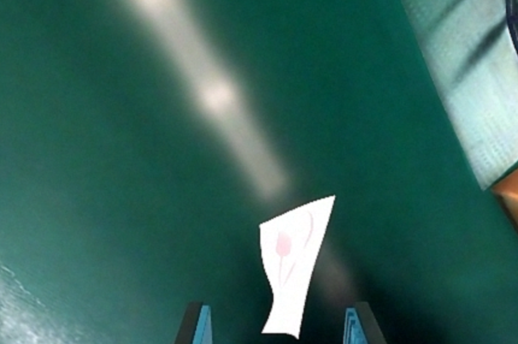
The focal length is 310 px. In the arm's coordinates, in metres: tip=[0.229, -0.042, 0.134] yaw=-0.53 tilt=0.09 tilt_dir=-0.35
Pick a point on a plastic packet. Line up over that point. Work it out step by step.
Plastic packet: pixel (283, 248)
Where the gripper would land: (263, 236)
Error right in the image ≈ 0.013 m
Error up in the image ≈ -0.007 m
Image right, in the arm's axes = (cos(yaw), sin(yaw)) = (cos(-0.53), sin(-0.53)) = (0.863, -0.506)
Image up, in the arm's axes = (-sin(yaw), cos(yaw)) = (0.506, 0.863)
Move = error right * image right + error up * image up = 0.013 * (0.863, -0.506) + (-0.007) * (0.506, 0.863) = (0.008, -0.013) m
Goal = tip + move = (0.229, -0.042) + (0.008, -0.013) = (0.237, -0.055) m
Distance to move = sqrt(0.008^2 + (-0.013)^2) = 0.015 m
Lined up before the move (within 0.02 m)? 0.015 < 0.02, so yes
